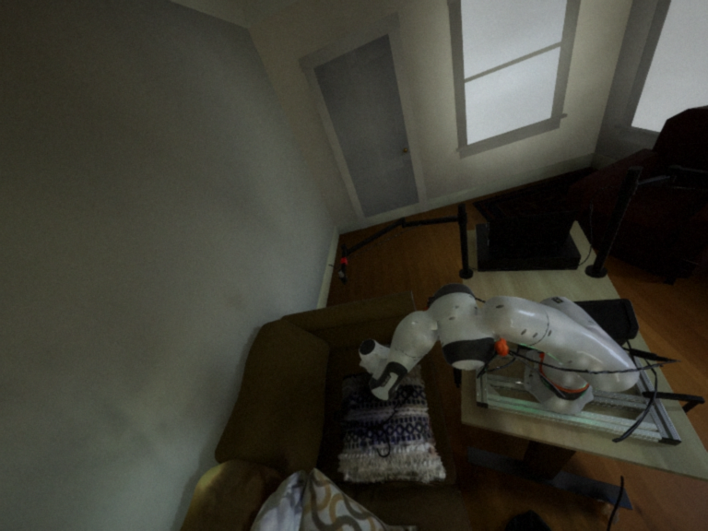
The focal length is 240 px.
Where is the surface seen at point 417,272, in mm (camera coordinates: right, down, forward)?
(689, 75, 2612)

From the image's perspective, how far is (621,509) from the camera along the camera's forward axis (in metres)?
1.055

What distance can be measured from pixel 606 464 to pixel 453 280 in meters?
1.467

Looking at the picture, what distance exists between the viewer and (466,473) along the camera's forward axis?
4.272ft

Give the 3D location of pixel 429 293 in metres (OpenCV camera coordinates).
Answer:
(0.733, 0.274, 2.333)

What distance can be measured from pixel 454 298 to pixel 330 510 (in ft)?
2.887

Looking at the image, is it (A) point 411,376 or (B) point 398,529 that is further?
(A) point 411,376

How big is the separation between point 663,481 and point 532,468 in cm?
58.4

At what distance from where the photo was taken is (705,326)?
143.9 centimetres

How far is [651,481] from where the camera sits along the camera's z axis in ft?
3.558

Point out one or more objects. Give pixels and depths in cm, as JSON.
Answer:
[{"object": "patterned woven furnishing", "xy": [408, 437], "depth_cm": 100.3}]

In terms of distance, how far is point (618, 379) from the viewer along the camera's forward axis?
521 mm

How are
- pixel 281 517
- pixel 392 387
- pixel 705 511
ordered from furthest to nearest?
pixel 705 511
pixel 281 517
pixel 392 387

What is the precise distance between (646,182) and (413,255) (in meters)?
2.023

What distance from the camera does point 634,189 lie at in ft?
2.838

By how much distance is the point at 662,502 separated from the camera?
103.4 cm

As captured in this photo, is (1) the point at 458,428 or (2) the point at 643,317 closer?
(1) the point at 458,428

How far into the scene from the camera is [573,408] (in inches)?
30.04
